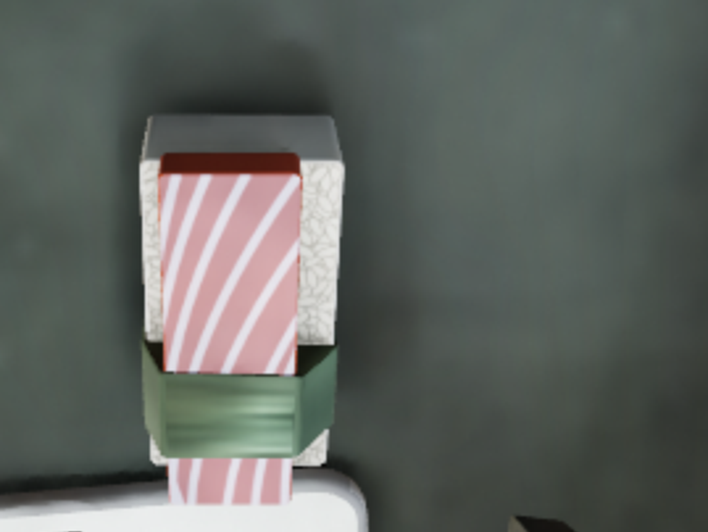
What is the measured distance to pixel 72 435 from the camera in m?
0.24

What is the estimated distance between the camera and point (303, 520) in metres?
0.25

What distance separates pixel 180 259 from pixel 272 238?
17 millimetres

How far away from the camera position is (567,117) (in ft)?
0.71

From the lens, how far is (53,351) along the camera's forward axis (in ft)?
0.76

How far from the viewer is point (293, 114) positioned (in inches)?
8.21

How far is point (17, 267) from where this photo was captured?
0.22m

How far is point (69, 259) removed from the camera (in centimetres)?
22.0

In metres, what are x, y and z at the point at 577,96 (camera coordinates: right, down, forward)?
(0.043, -0.034, 0.213)

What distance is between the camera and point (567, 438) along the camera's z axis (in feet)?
0.85

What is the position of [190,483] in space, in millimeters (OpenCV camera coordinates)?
(-33, 44, 212)

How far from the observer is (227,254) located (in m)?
0.19

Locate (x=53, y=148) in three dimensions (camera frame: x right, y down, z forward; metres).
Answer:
(-0.060, -0.024, 0.207)
